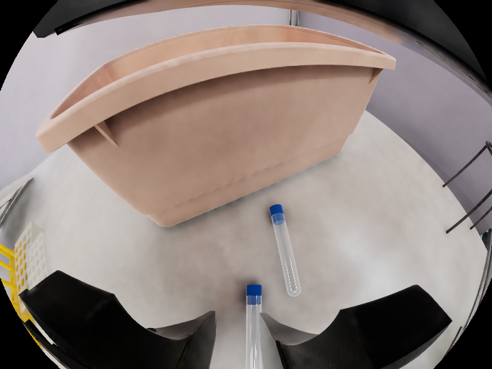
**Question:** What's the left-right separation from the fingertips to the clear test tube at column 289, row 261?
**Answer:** For the clear test tube at column 289, row 261: 4.2 centimeters to the right.

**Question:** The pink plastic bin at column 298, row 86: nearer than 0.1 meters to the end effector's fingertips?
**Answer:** no

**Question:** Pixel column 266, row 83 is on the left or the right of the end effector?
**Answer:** Right, no doubt.

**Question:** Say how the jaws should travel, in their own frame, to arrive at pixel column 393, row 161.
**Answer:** In the end effector's frame, the offset from the fingertips to pixel column 393, row 161 is 23.6 centimeters to the right, 9.8 centimeters up and 13.4 centimeters forward.

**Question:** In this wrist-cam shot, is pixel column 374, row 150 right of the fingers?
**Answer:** yes

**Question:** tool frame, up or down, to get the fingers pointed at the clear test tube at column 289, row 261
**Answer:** For pointing at the clear test tube at column 289, row 261, the required vertical shift in the end effector's frame is up.

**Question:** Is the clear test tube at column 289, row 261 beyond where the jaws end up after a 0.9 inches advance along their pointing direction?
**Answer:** yes

